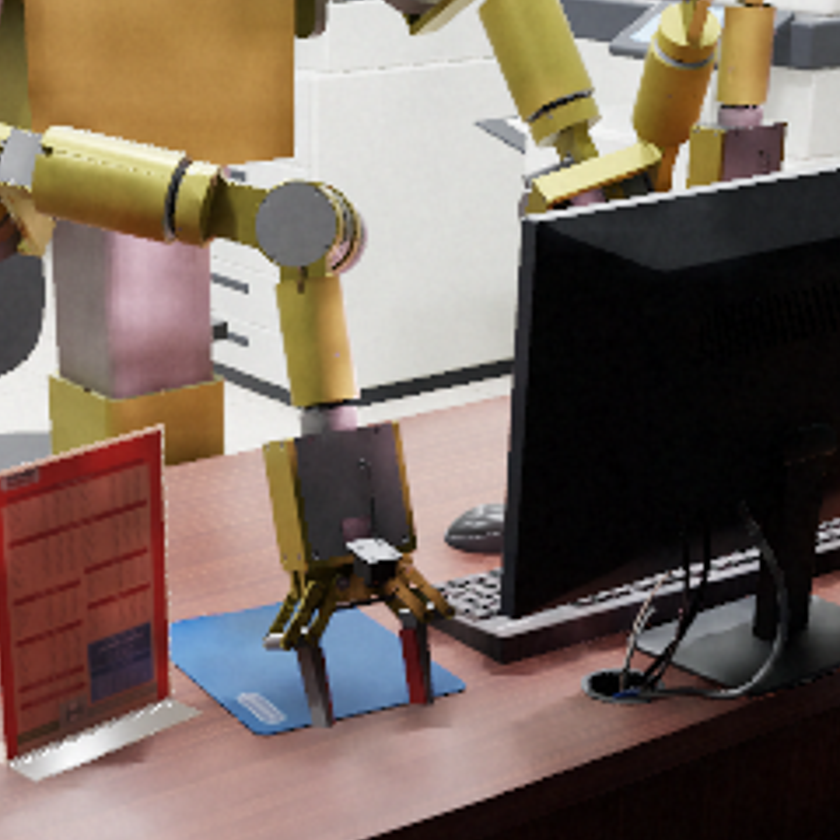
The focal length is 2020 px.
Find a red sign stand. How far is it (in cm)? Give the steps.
Pixel: (78, 505)
Edges: (53, 455), (94, 757)
Span in the image = √((94 - 53)² + (757 - 455)²) = 305 px
Physical span ≈ 21.8 cm
Distance from the camera = focal length · physical span / span in the image = 2020 · 21.8 / 305 = 144.4 cm
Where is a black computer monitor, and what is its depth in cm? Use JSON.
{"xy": [631, 400], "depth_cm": 140.8}
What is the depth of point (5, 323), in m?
2.95
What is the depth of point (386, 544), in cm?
141.8
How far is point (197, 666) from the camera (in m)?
1.55
